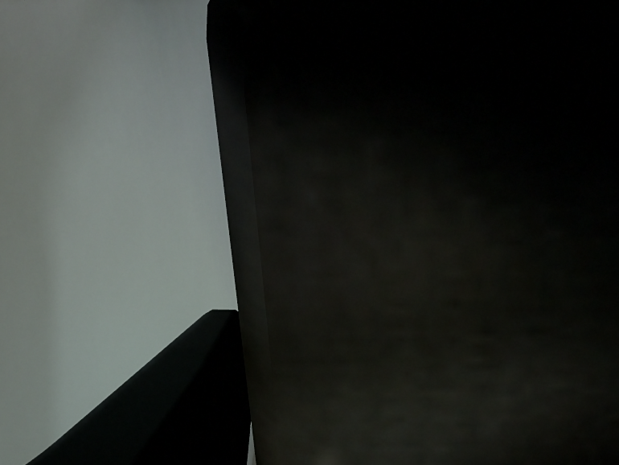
The remaining forward travel before the fingers are even with the surface at (48,71) is 11.1 centimetres.
Lining my fingers up with the surface at (94,373) takes a sideways move of 6.9 centimetres left.
In the pointing direction, the distance still to close between the jaws and the surface at (100,281) is 7.7 centimetres.
The left/right gap between the gripper fingers and the surface at (48,71) measures 8.2 centimetres left.
Relative to the end effector, the surface at (100,281) falls on the left.
